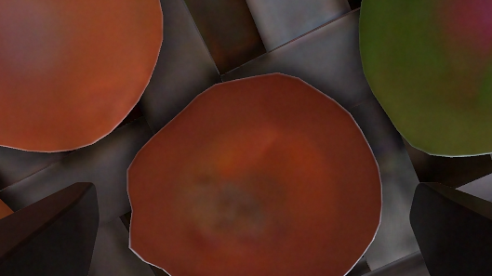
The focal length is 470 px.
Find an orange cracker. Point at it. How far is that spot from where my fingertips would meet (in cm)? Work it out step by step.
Where the fingertips would meet: pixel (255, 204), depth: about 10.9 cm
Orange cracker: pixel (254, 229), depth: about 11.5 cm
Forward = object depth - fingertip depth = 11.5 - 10.9 = 0.6 cm
Right of the fingertips: about 0.0 cm
Down from the fingertips: about 0.6 cm
Total distance = sqrt(forward^2 + right^2 + down^2) = sqrt(0.6^2 + 0.0^2 + 0.6^2) = 0.8 cm
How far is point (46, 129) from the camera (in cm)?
10.5
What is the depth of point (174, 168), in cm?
10.8
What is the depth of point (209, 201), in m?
0.112
